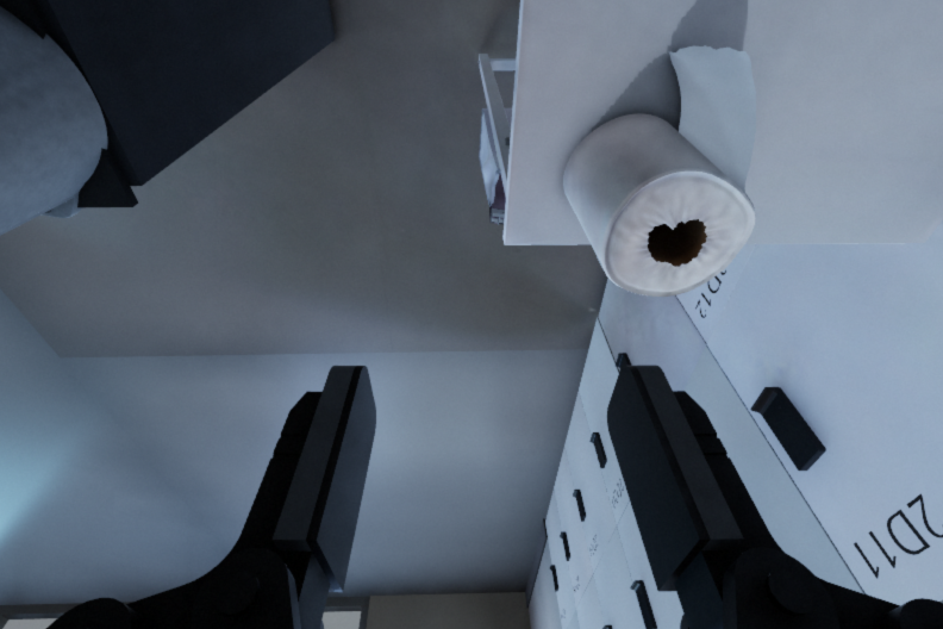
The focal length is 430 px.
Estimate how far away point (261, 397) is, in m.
1.712
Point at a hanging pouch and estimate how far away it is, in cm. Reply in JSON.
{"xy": [492, 164], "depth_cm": 54.8}
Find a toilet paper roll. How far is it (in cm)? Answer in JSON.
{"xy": [638, 229], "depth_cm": 27.1}
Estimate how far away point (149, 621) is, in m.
0.060
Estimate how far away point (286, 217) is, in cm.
121.6
